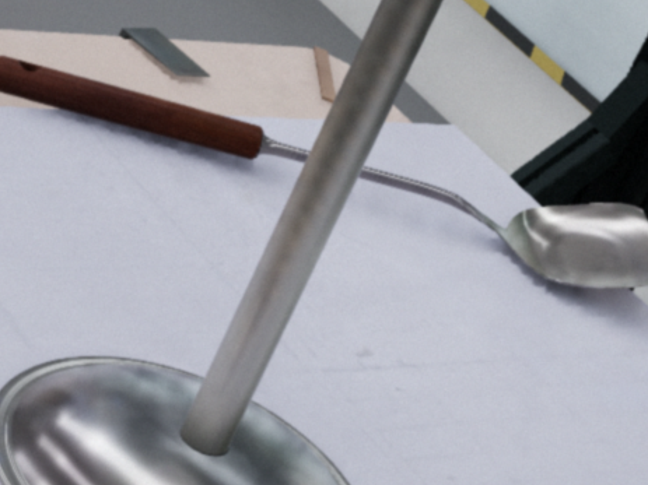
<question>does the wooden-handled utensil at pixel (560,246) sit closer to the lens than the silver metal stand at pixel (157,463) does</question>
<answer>no</answer>
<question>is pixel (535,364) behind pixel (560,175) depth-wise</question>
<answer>no</answer>
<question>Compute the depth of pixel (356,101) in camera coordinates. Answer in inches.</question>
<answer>32.4</answer>
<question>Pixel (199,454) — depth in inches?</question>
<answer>34.9</answer>
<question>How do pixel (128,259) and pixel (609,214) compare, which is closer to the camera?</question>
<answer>pixel (128,259)</answer>
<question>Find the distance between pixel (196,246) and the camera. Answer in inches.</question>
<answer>42.0</answer>
